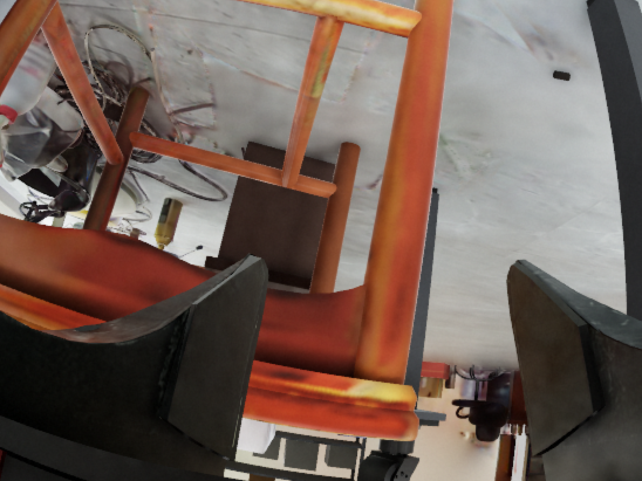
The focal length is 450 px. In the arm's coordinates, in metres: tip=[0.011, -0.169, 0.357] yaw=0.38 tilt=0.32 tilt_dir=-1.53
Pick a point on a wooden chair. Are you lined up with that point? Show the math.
Wooden chair: pixel (68, 284)
Going straight down, the gripper lands: above the image
Error right in the image ≈ -0.200 m
Error up in the image ≈ -0.097 m
Image right, in the arm's axes = (cos(yaw), sin(yaw)) = (cos(0.38), sin(0.38)) = (0.929, 0.371)
Image up, in the arm's axes = (-sin(yaw), cos(yaw)) = (-0.371, 0.929)
Move = error right * image right + error up * image up = -0.200 * (0.929, 0.371) + (-0.097) * (-0.371, 0.929) = (-0.150, -0.164) m
Goal = tip + move = (0.011, -0.169) + (-0.150, -0.164) = (-0.139, -0.333) m
Distance to move = sqrt((-0.150)^2 + (-0.164)^2) = 0.222 m
Lined up (within 0.02 m)? 0.222 >= 0.02, so no
